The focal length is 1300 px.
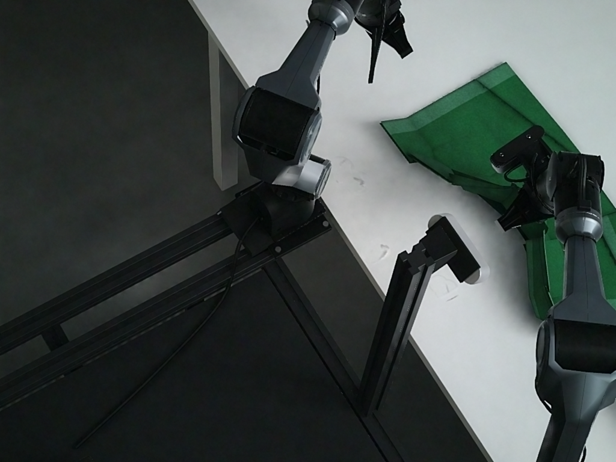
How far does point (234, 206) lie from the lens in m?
1.964

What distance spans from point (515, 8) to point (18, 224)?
1192mm

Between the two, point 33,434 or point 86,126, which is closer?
point 33,434

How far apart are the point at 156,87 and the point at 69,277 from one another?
0.489 meters

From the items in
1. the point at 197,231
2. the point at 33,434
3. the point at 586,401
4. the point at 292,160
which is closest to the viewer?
the point at 586,401

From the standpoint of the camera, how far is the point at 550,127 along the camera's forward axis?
2053mm

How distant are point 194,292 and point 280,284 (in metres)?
0.135

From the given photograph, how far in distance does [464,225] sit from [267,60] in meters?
0.416

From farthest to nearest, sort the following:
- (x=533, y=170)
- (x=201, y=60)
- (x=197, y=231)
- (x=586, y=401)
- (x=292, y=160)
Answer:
(x=201, y=60) > (x=197, y=231) > (x=533, y=170) > (x=292, y=160) > (x=586, y=401)

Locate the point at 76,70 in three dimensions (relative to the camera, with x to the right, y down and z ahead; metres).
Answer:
(-0.521, -0.361, 2.923)

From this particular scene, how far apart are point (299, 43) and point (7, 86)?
146.2cm

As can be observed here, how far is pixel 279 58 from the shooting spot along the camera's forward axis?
2091 mm

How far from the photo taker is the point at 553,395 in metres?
1.487

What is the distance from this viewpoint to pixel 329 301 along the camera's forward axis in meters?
2.728

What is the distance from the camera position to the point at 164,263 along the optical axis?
1.950 metres

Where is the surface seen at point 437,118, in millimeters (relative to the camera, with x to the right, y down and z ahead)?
(205, -179, 2054)

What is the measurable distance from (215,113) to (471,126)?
65.4cm

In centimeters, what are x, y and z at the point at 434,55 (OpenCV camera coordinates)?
(20.5, -28.5, 210.7)

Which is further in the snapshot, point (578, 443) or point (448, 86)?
point (448, 86)

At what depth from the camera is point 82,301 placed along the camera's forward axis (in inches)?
75.24

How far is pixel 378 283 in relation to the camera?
1.940 m

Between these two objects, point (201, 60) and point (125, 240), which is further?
point (201, 60)

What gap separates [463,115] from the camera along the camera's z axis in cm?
205.9
